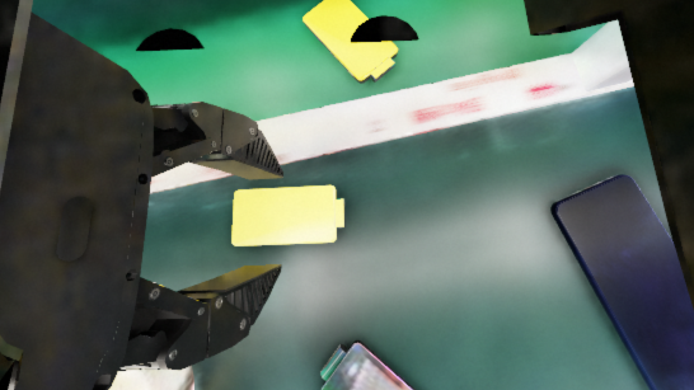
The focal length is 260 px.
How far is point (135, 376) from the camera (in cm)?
18.3
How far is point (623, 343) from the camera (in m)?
0.20
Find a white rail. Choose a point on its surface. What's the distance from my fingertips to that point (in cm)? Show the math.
Where the fingertips would meet: pixel (267, 220), depth ≈ 19.9 cm
White rail: pixel (525, 79), depth ≈ 24.0 cm
Forward = object depth − fingertip depth = 24.0 − 19.9 = 4.1 cm
Right of the fingertips ≈ 22.4 cm
Down from the fingertips ≈ -12.4 cm
Distance = √(forward² + right² + down²) = √(4.1² + 22.4² + (-12.4)²) = 25.9 cm
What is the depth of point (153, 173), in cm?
8.7
